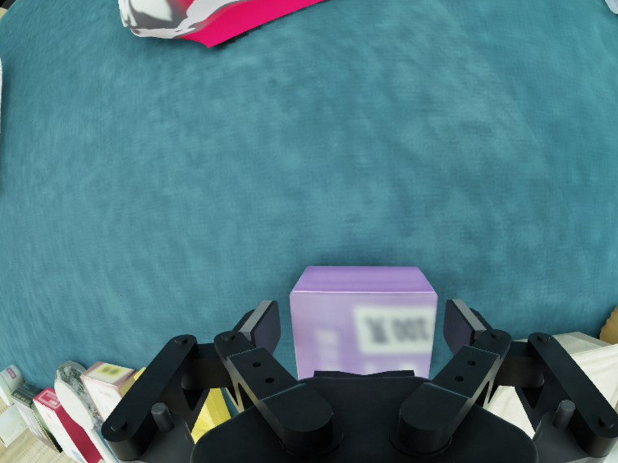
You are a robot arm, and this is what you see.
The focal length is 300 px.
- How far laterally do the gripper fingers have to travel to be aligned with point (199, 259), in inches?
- 4.1 in to the left.
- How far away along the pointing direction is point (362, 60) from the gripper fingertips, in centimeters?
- 2.5 cm.
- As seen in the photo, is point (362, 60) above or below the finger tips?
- Above.
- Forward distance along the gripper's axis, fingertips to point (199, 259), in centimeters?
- 2.5 cm.
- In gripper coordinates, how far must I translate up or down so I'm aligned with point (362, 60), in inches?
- 5.5 in up.
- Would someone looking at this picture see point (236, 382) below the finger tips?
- Yes.
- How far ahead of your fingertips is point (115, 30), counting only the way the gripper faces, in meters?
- 0.026 m.
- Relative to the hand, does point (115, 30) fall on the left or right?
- Left.
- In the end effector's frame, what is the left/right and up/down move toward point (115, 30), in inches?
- 7.7 in to the left and 8.2 in up.
